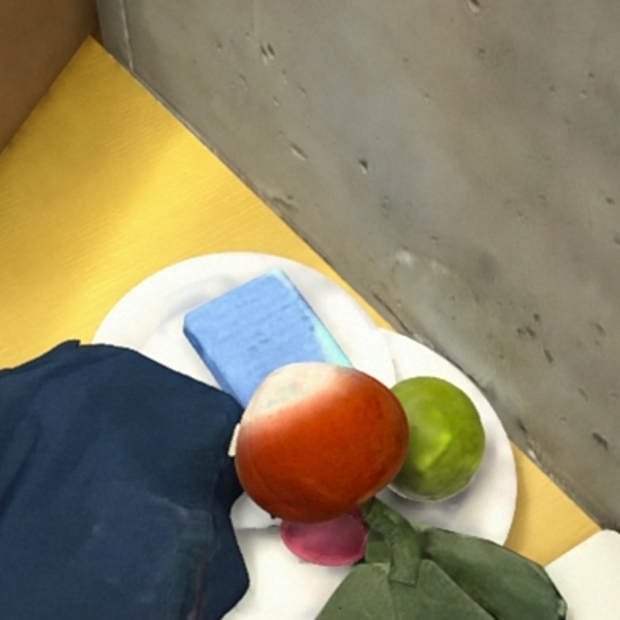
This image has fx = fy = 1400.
From where the camera stands, is pixel x=83, y=195 or pixel x=474, y=512 closer?
pixel x=474, y=512
Tell me how far into the scene pixel x=335, y=325 sits, measured from the camera. Report lengths in inches. Digits only.
33.2
Who is nearer to the camera, pixel x=173, y=595 or pixel x=22, y=200?
pixel x=173, y=595
What's the camera's distance to pixel x=395, y=119 in inches? Digits only.
29.7
